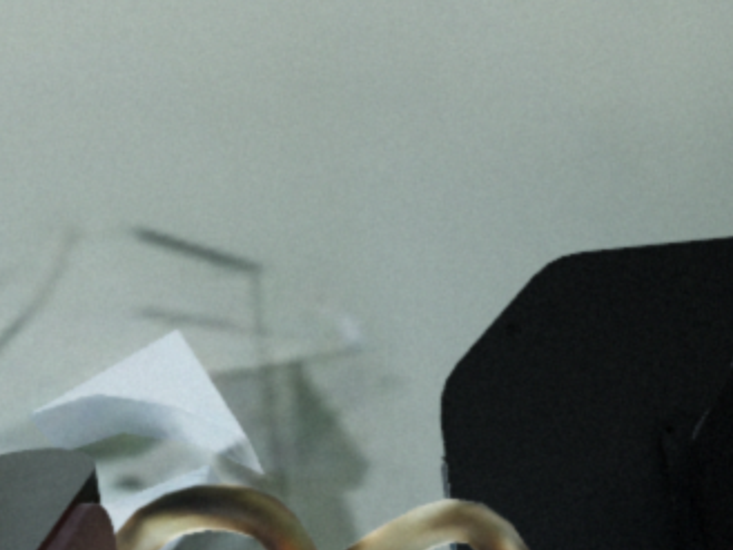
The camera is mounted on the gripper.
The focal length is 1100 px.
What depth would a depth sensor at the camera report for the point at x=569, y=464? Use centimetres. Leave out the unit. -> 85.3
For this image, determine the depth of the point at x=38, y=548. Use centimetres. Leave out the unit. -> 13.8
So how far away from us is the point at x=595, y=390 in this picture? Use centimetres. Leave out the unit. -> 88.3
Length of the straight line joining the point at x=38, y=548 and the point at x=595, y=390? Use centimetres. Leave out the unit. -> 78.2
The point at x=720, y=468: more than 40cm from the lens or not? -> Yes
